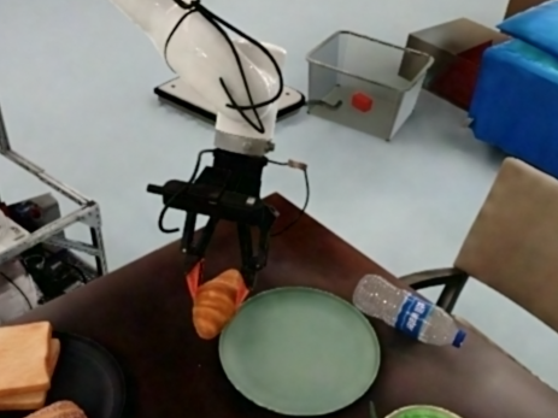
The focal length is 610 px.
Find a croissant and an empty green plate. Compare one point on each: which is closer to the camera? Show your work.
Croissant: pixel (209, 310), depth ≈ 92.8 cm
Empty green plate: pixel (292, 328), depth ≈ 104.1 cm
Compare the depths: 92.8 < 104.1
Closer to the camera: croissant
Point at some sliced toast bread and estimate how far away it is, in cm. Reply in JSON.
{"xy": [12, 357], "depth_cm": 87.0}
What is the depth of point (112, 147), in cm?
270.5
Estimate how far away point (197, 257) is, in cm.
93.4
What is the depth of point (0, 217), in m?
1.413
